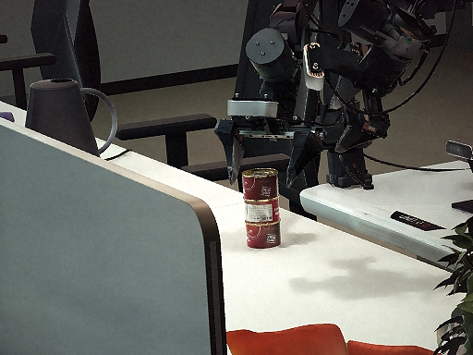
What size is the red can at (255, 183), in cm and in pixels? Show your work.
Physical size: about 5.3 cm
Edge pixels: (243, 185), (278, 182)
Size in pixels = sqrt((278 - 243)^2 + (185 - 182)^2) = 35 px
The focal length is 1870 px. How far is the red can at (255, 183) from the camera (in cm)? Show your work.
Depth = focal length * physical size / size in pixels = 1870 * 5.3 / 35 = 283.2 cm
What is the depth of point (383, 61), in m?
2.52
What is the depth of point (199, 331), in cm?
162.4
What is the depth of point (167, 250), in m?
1.66
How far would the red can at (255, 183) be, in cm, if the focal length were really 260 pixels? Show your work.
Depth = focal length * physical size / size in pixels = 260 * 5.3 / 35 = 39.4 cm
